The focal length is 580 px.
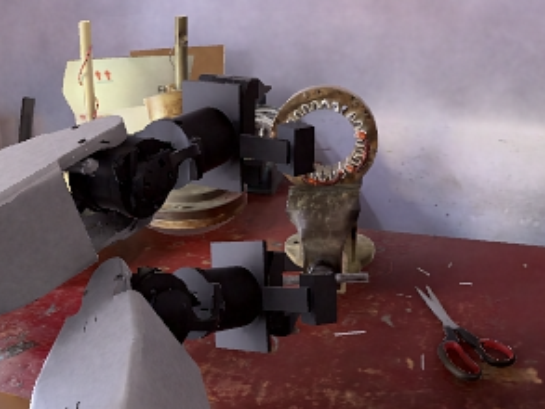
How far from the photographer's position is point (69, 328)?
37.9 centimetres

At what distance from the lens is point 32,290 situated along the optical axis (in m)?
0.405

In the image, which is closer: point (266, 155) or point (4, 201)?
point (4, 201)

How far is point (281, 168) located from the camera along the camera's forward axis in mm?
509

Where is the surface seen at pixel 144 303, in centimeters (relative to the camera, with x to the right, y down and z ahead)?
(-8.6, 6.4, 37.6)

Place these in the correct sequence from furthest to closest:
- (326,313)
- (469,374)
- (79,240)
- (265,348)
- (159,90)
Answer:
(159,90) → (469,374) → (265,348) → (326,313) → (79,240)

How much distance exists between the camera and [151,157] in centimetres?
42.9

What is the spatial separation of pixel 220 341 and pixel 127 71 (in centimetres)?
74.1

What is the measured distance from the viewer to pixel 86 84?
1054mm

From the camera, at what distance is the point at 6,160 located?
1.333 ft

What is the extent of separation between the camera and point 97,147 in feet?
1.347

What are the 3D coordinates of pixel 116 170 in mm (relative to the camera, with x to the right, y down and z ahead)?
(-110, -26, 402)

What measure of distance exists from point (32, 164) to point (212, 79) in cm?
21.4

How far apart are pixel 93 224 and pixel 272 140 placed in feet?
0.540

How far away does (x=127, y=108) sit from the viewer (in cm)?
119.8

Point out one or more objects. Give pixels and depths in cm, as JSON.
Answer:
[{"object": "brown motor stator", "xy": [354, 108], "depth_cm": 75.6}, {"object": "cream fan motor", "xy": [86, 56], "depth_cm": 101.9}]

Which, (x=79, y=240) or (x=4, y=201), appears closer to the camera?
(x=4, y=201)

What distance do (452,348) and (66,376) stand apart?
507 millimetres
